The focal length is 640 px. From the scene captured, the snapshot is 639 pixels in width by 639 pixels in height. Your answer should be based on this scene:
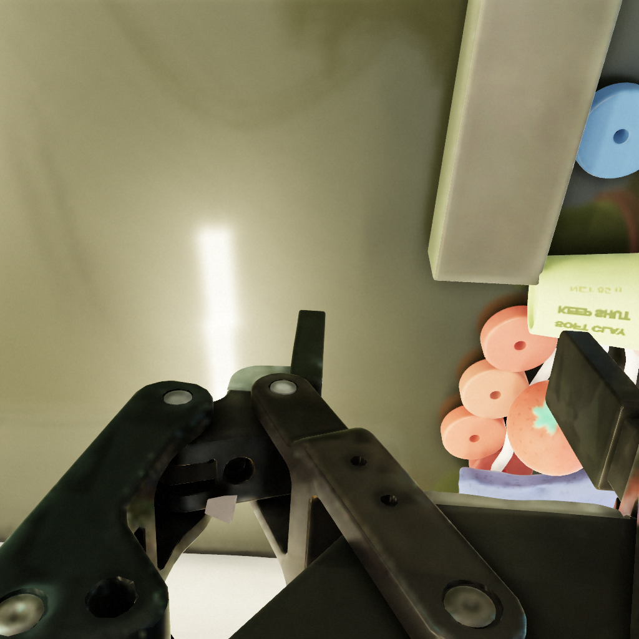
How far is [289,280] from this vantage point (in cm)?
31.4

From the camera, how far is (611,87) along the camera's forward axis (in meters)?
0.250

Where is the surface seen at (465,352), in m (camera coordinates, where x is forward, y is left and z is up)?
(0.338, -0.078, -0.017)

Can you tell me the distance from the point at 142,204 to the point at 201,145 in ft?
0.138

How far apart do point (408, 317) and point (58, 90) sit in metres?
0.190

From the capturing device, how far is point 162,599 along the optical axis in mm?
73

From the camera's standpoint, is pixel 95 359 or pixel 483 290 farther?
pixel 95 359

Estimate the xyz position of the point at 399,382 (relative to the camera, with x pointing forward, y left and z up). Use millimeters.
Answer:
(352, -44, -35)

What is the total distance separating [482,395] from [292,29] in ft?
0.672

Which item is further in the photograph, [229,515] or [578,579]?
[229,515]

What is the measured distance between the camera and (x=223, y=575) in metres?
0.427

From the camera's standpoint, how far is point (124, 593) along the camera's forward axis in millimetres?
75

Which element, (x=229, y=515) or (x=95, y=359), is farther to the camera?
(x=95, y=359)

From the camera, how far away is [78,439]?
1.276 ft

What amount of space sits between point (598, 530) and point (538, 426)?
0.222m

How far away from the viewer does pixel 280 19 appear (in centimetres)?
24.3

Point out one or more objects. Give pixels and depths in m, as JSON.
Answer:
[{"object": "red disc", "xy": [505, 332], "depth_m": 0.315}]

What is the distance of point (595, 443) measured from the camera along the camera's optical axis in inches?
5.37
